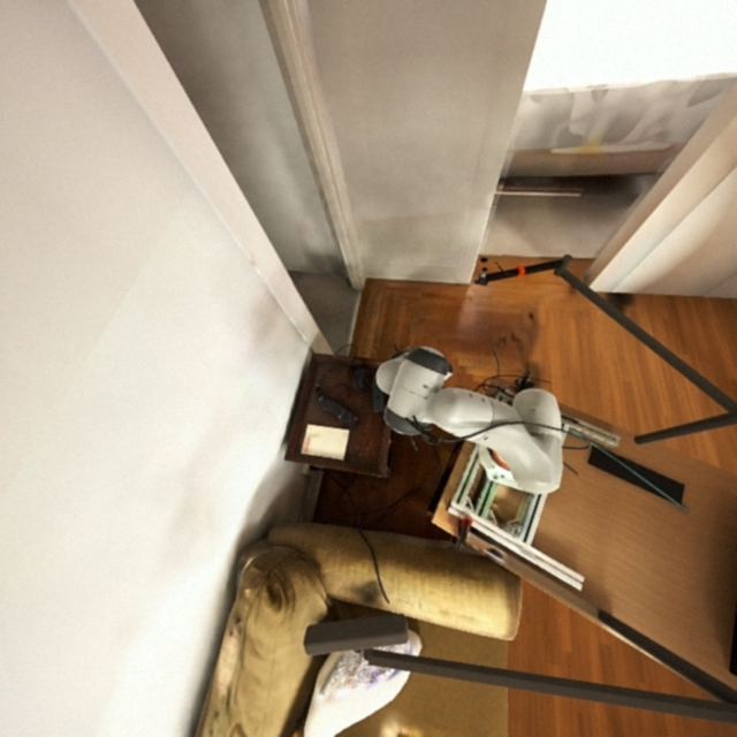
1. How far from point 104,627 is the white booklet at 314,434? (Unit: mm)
758 millimetres.
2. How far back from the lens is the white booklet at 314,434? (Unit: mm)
1227 millimetres.
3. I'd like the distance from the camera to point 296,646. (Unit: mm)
870 millimetres.
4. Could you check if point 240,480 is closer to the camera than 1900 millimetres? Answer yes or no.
Yes.
